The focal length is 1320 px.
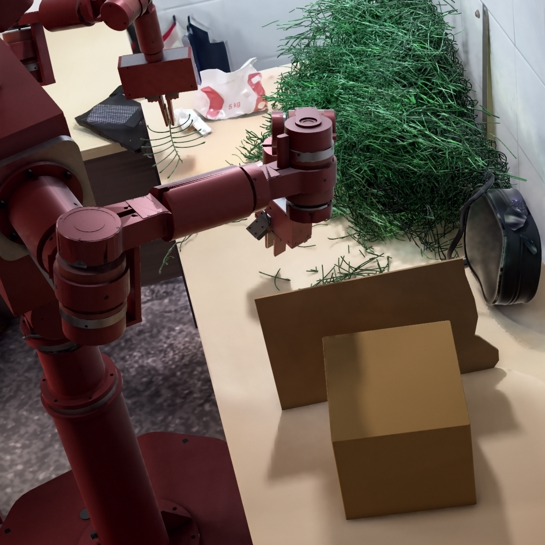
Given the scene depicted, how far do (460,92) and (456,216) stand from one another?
27.7 centimetres

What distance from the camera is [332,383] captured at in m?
1.88

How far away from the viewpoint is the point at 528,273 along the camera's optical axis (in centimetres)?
211.2

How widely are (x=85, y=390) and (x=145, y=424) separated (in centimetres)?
97.7

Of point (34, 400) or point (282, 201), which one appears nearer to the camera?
point (282, 201)

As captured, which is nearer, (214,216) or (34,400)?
(214,216)

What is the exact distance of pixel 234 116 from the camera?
273.9 cm

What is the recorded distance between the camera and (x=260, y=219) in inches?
88.31

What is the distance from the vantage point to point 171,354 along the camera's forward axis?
11.132 feet

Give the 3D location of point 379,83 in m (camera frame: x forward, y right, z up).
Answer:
(2.402, 0.195, 0.345)

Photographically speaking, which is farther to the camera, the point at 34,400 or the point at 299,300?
the point at 34,400

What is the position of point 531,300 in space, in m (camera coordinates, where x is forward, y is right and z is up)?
(2.194, 0.431, -0.047)

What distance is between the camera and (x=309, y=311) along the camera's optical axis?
2.02 metres

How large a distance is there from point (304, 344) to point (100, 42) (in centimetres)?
139.7

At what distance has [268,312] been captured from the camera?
201.0cm

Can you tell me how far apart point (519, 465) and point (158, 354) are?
5.281 ft

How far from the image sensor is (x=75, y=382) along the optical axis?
223.7 cm
